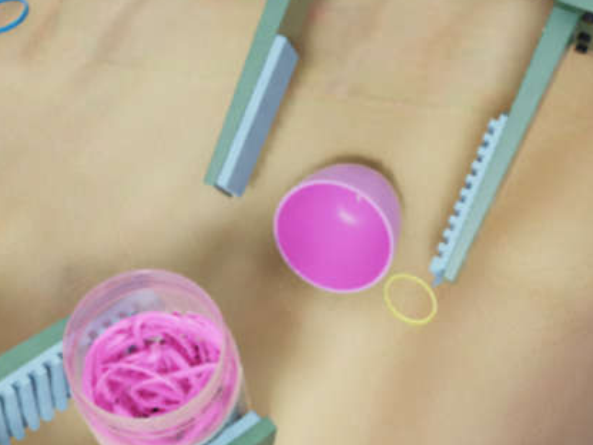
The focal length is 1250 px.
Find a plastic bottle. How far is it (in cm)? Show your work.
Pixel: (178, 438)
Edges: (81, 413), (223, 318)
Span in the image = sqrt((223 - 81)^2 + (413 - 318)^2) = 171 px
Actual span: about 3.5 cm
Distance from the camera = focal length * actual span / span in the image = 1250 * 3.5 / 171 = 25.6 cm
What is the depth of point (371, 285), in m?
0.369
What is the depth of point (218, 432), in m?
0.261
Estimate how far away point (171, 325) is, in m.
0.275
